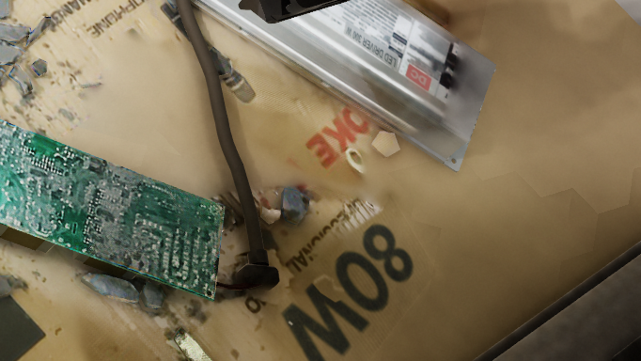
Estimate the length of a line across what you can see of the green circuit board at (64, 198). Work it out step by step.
True size ≈ 6.8 cm
Opposite edges: (44, 252), (83, 151)
Size in the image = √((83 - 44)² + (252 - 151)²) = 108 px
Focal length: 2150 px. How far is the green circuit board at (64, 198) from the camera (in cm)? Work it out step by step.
Distance from the camera = focal length · true size / size in the image = 2150 · 6.8 / 108 = 135.4 cm
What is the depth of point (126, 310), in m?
1.327
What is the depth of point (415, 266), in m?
1.459
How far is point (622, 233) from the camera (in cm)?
157.1
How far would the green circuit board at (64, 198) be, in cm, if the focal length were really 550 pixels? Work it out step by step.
Distance from the camera = focal length · true size / size in the image = 550 · 6.8 / 108 = 34.6 cm
